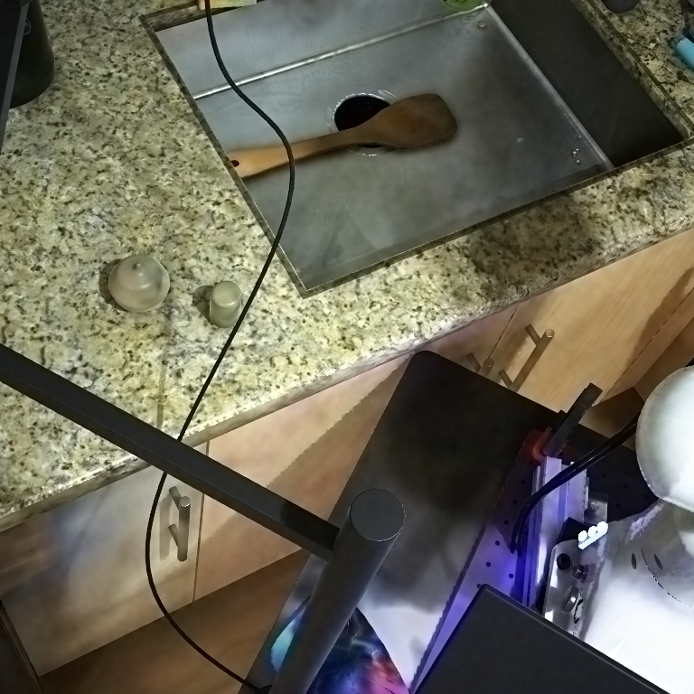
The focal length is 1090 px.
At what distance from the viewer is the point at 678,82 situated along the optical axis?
4.338 ft

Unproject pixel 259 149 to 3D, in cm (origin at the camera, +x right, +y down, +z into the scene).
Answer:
(-10.9, -24.7, 136.6)

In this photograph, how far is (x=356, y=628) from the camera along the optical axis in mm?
1045

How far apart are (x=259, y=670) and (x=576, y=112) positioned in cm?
85.3

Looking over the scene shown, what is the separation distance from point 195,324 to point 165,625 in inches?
33.76

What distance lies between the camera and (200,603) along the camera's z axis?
5.885 ft

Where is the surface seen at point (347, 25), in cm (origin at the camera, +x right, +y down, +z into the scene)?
(0.1, -42.3, 143.5)

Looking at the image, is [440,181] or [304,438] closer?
[304,438]

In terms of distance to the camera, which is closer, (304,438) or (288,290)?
(288,290)

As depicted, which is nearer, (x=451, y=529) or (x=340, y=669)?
(x=340, y=669)

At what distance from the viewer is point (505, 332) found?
133.9 cm

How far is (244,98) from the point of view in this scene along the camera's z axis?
84.3cm

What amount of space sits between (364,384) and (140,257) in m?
0.321

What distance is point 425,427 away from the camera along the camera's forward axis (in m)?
1.183

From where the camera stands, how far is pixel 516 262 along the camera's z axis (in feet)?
3.807

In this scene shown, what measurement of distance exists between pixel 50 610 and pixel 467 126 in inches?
32.37

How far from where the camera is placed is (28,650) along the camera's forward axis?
145.9 cm
